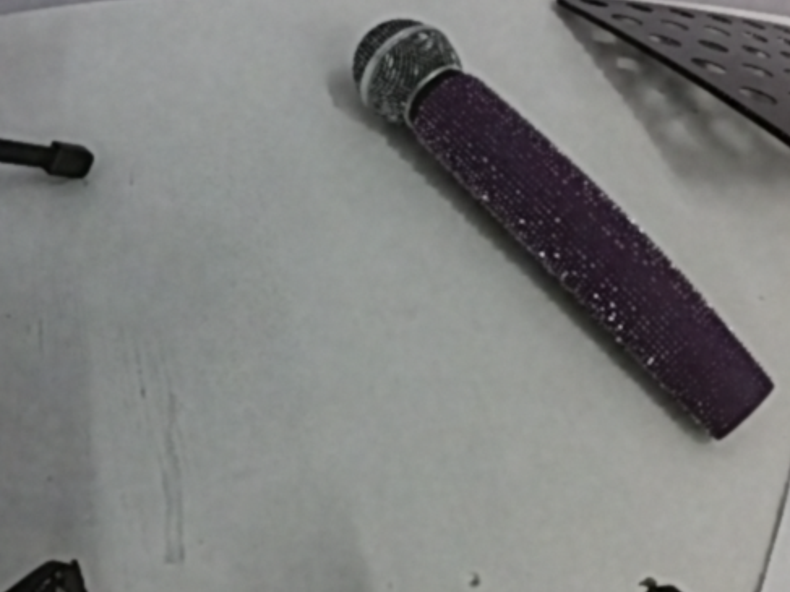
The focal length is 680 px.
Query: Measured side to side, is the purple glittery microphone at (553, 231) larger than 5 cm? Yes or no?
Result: no
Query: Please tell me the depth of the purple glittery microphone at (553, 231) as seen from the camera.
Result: 25.1 cm
